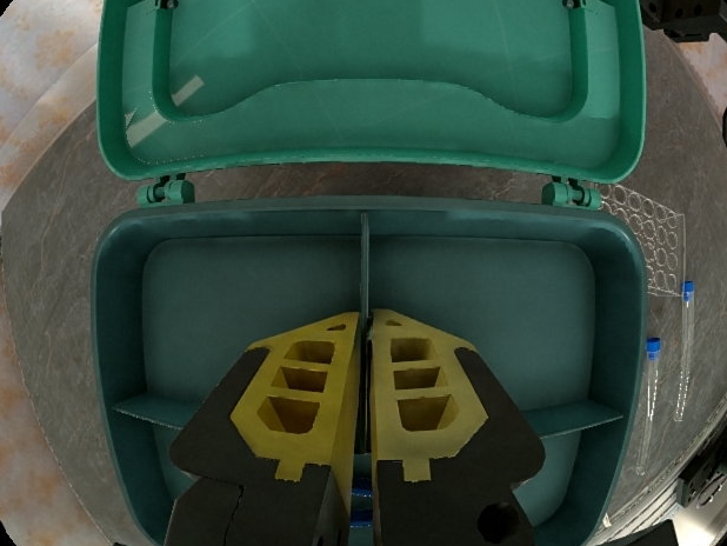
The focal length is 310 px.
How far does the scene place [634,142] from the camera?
0.079 m

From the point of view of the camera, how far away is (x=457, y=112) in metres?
0.091

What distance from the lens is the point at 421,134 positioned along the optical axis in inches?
3.75

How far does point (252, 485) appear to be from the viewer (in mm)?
32

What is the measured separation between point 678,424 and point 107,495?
677 millimetres

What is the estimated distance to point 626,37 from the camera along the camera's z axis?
6.4cm

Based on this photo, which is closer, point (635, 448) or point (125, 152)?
point (125, 152)

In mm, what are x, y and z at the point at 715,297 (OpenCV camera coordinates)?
(430, 31, 195)

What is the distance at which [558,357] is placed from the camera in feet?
0.352

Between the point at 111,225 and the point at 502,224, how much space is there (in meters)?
0.141

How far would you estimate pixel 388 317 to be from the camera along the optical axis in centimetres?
9.3

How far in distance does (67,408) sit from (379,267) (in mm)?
396

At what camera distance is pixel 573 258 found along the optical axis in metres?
0.109

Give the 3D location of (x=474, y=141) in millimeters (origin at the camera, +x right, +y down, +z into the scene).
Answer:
(38, -45, 95)

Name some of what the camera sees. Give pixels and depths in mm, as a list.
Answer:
- clear test tube (686,344): 186 mm

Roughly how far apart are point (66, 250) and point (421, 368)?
370 millimetres

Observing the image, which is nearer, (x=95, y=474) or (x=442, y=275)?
(x=442, y=275)

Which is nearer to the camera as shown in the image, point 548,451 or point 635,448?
point 548,451
